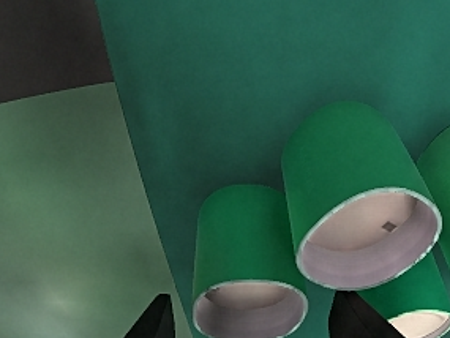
**So how long's the green pod near (340, 157) (cm)?**
4.2 cm.

